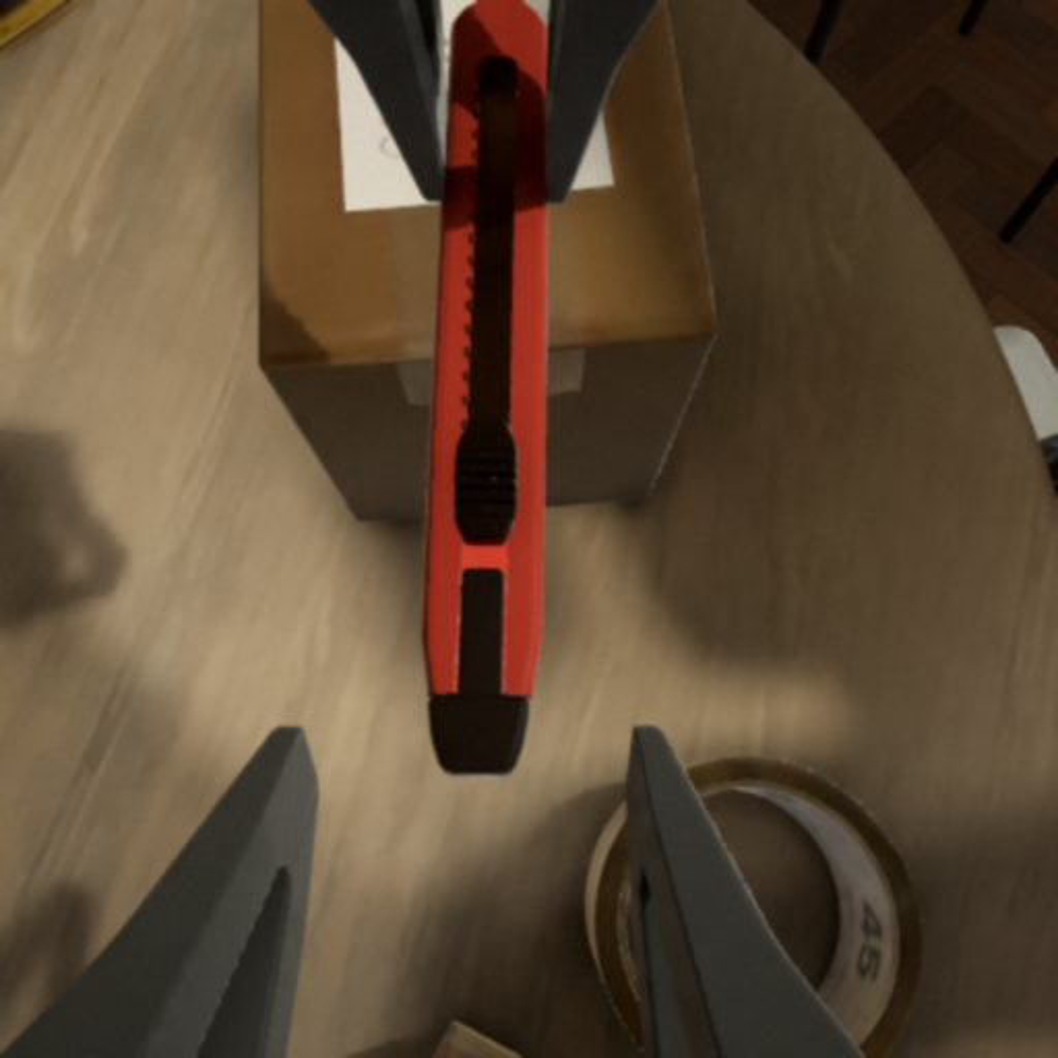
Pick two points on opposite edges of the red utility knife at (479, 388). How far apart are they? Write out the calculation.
True size ≈ 1.7 cm
Endpoints: (432, 388), (545, 390)
Size in the image = √((545 − 432)² + (390 − 388)²) = 113 px
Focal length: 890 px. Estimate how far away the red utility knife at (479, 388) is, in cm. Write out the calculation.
Depth = focal length × true size ÷ size in the image = 890 × 1.7 ÷ 113 = 13.4 cm
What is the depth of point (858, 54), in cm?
133.6
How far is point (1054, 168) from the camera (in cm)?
110.7
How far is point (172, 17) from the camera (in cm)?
39.9
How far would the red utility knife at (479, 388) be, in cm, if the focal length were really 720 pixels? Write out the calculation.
Depth = focal length × true size ÷ size in the image = 720 × 1.7 ÷ 113 = 10.8 cm
